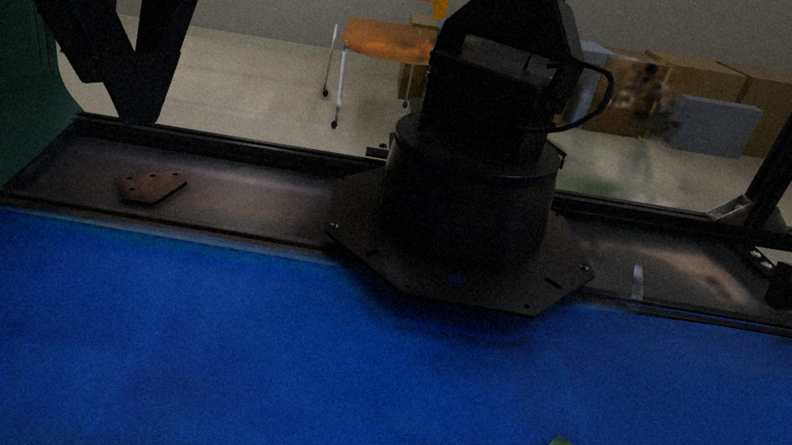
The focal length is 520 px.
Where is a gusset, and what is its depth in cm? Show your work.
Position in the image: (150, 187)
Opposite edges: (119, 191), (183, 186)
Span in the image = √((183 − 119)² + (191 − 186)²) = 64 px
Actual span ≈ 5.5 cm
Distance from the camera = focal length × actual span / span in the image = 520 × 5.5 / 64 = 44.7 cm
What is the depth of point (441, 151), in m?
0.364
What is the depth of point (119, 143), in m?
0.544
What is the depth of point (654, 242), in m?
0.521
